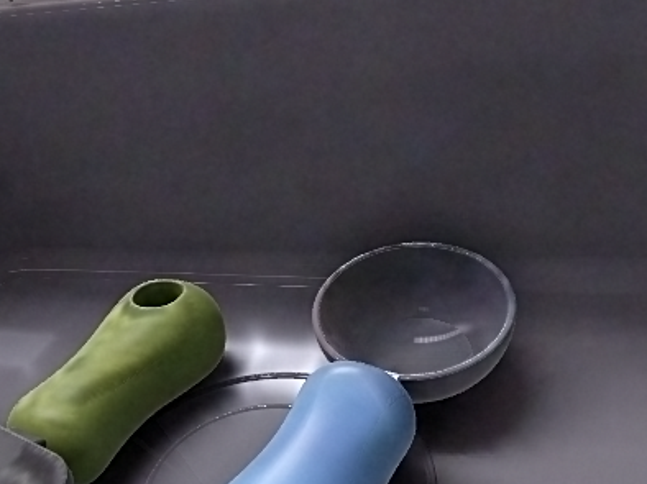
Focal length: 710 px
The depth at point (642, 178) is 14.9 cm.
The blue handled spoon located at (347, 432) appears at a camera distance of 9.6 cm.
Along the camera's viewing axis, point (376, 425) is 9.8 cm out.
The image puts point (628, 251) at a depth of 15.6 cm.
